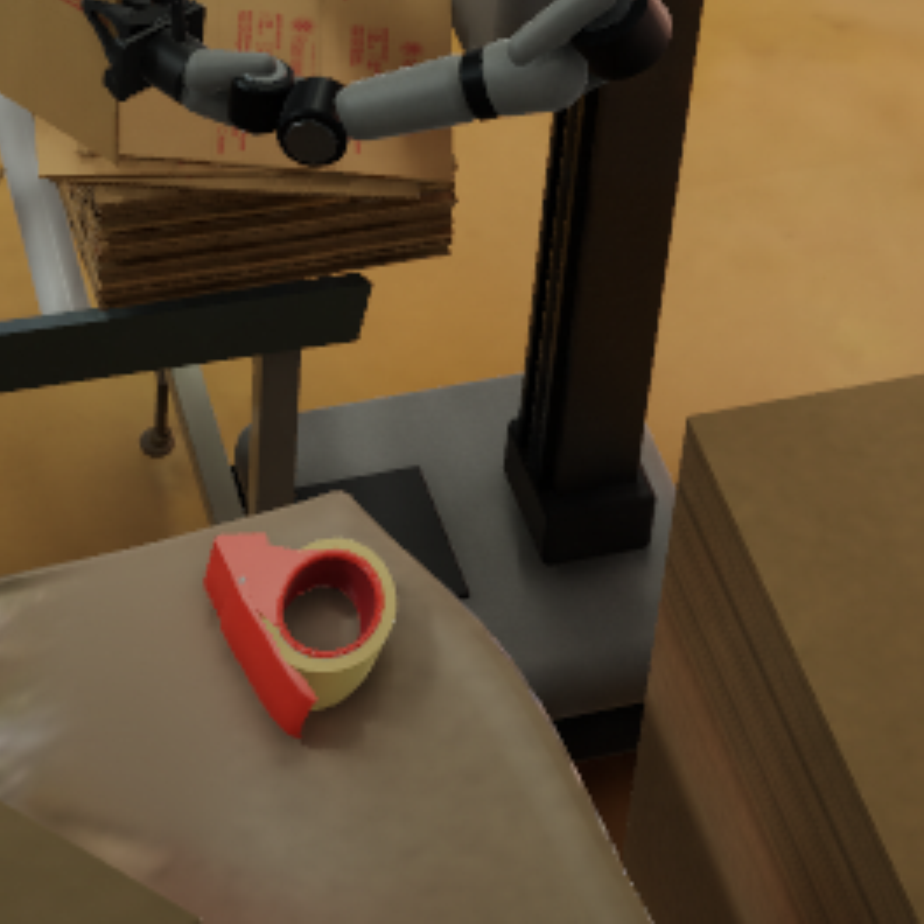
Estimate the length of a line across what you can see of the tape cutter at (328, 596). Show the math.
Real span ≈ 14.9 cm
Edge pixels: (233, 650), (384, 565)
Span in pixels = √((384 - 233)² + (650 - 565)²) = 173 px
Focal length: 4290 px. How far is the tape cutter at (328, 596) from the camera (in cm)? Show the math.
Depth = focal length · real span / span in pixels = 4290 · 14.9 / 173 = 369.5 cm
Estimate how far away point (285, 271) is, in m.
4.21
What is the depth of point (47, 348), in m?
4.17
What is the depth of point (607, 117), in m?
4.36
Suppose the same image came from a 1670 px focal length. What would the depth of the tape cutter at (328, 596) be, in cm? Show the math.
Depth = focal length · real span / span in pixels = 1670 · 14.9 / 173 = 143.8 cm
